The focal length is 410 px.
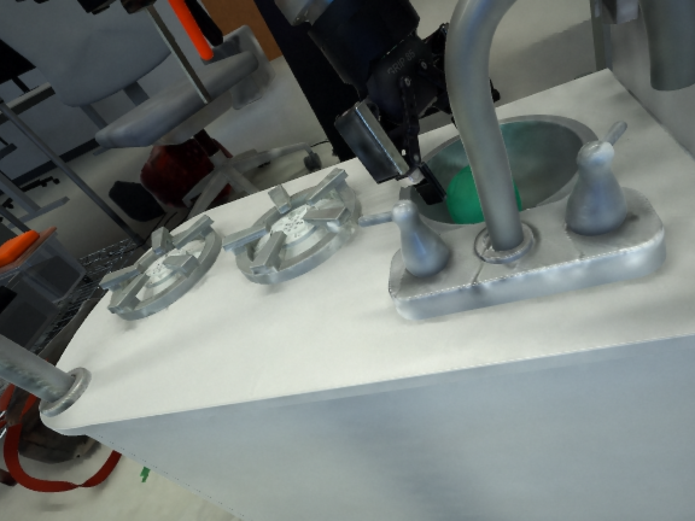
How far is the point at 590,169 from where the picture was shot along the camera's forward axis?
0.630ft

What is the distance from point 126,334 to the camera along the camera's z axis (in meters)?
0.411

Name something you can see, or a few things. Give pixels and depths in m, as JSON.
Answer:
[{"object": "toy tap spout", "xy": [485, 18], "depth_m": 0.153}, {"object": "plastic box", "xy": [51, 258], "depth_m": 1.457}, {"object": "tap handle", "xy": [601, 203], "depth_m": 0.199}]

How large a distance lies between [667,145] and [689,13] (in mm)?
153

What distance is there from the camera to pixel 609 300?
20.1 cm

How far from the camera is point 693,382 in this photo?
20.4 cm

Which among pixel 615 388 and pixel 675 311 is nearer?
pixel 675 311

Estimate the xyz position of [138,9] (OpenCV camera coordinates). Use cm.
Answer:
(-23.4, -28.4, 48.0)

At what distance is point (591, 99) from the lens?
13.41 inches

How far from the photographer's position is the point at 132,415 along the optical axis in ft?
1.035

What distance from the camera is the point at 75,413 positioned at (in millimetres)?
352

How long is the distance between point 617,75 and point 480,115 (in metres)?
0.267

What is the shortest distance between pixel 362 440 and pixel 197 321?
177mm

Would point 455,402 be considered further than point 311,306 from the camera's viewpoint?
No

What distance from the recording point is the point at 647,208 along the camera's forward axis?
0.208 metres

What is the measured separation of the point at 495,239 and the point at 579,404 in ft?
0.366

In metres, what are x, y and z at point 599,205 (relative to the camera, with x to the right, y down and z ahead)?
(0.130, -0.028, 0.200)

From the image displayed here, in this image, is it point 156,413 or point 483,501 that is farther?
point 483,501
